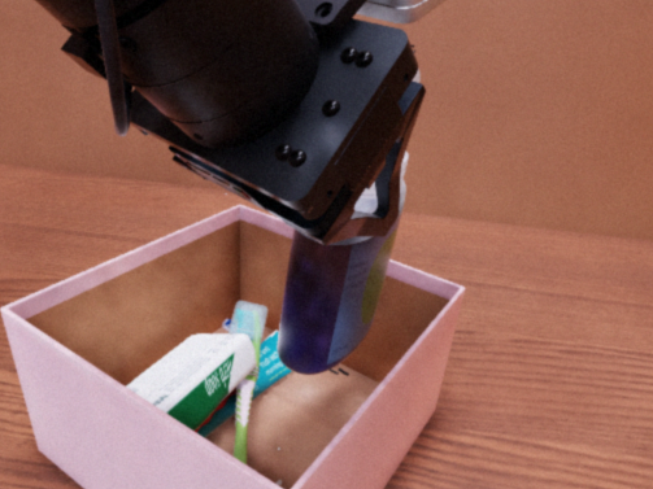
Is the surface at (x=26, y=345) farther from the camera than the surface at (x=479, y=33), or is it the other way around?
The surface at (x=479, y=33)
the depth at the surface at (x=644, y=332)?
Approx. 48.1 cm
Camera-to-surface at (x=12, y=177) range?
Approx. 68.3 cm
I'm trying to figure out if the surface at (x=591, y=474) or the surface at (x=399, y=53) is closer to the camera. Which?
The surface at (x=399, y=53)
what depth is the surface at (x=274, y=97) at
Approx. 16.0 cm
